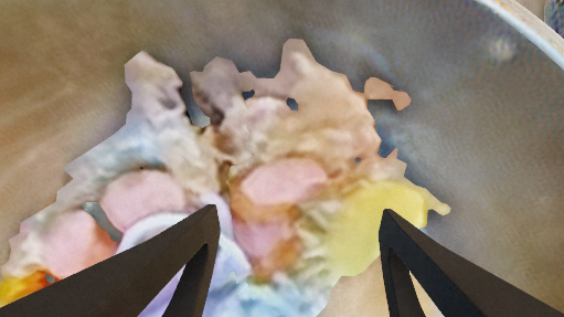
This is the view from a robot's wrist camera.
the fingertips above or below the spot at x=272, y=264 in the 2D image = above
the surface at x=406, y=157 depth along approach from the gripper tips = 4 centimetres
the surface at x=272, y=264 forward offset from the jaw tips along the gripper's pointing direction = 1 centimetre
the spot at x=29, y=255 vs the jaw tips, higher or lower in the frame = lower
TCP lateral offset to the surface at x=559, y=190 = 10 centimetres to the right
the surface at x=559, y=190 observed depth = 12 centimetres
